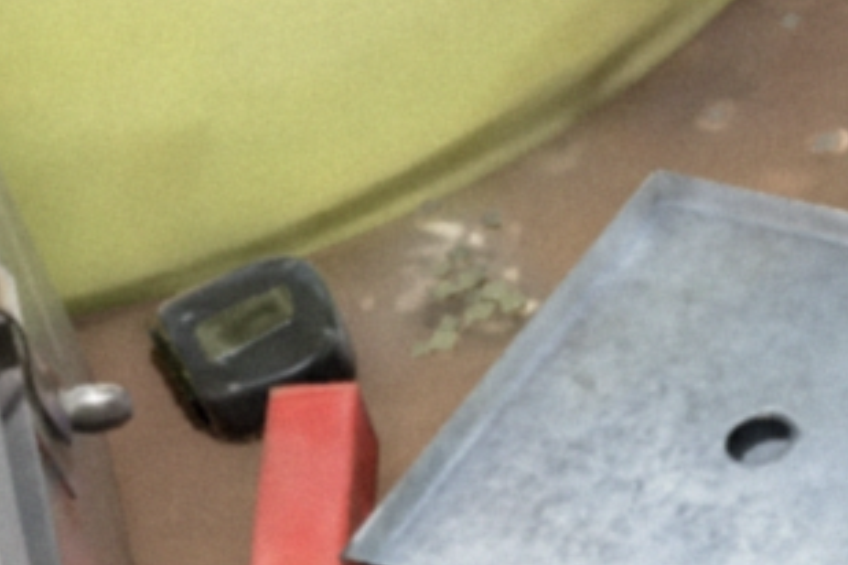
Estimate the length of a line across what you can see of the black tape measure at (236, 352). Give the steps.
Actual size ≈ 7.1 cm
Edge pixels: (181, 384), (334, 298)
Size in the image = √((334 - 181)² + (384 - 298)²) = 176 px
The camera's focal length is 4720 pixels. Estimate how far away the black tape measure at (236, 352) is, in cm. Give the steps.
Depth = focal length · actual size / size in the image = 4720 · 7.1 / 176 = 190.4 cm
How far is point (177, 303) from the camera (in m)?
1.941
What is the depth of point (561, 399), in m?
1.844
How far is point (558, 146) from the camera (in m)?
2.007
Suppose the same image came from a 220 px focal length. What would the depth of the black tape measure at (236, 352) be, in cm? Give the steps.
Depth = focal length · actual size / size in the image = 220 · 7.1 / 176 = 8.9 cm
